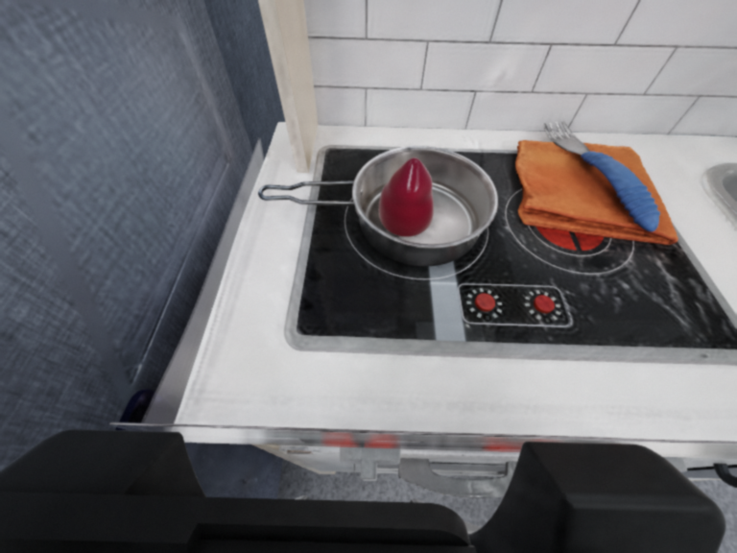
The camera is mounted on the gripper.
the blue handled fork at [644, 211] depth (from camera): 222 mm
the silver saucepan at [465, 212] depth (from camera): 244 mm
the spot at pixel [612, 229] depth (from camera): 232 mm
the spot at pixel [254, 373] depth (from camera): 178 mm
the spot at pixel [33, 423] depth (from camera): 172 mm
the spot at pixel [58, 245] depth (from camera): 183 mm
